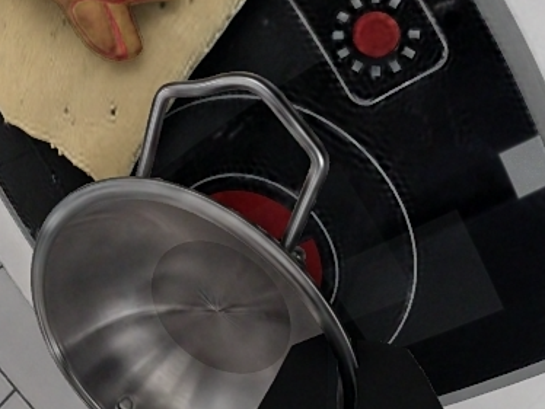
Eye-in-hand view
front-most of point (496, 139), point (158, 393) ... Point (496, 139)
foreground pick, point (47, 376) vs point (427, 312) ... Point (427, 312)
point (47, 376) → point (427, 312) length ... 179 mm
